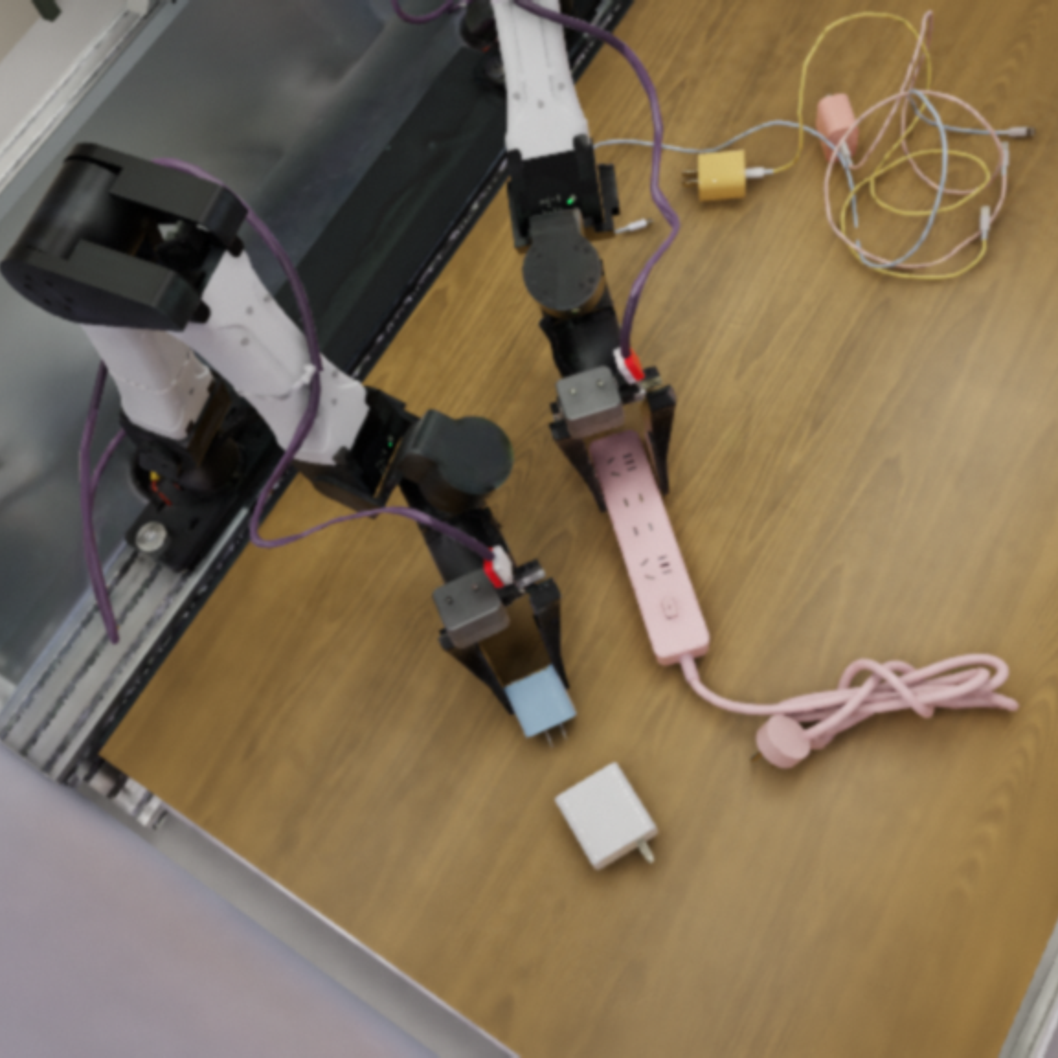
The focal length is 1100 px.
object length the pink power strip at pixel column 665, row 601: 9 inches
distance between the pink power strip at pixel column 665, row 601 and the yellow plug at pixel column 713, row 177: 17 inches
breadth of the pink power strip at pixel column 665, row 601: 2 inches
